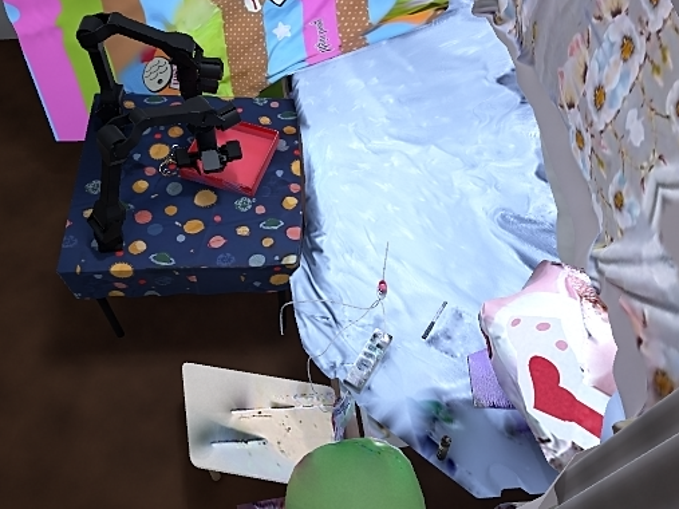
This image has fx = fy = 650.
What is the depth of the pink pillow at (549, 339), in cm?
162.3
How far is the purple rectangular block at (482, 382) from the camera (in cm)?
164.7
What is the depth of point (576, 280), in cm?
169.5
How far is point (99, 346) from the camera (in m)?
2.233
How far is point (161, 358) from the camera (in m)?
2.228
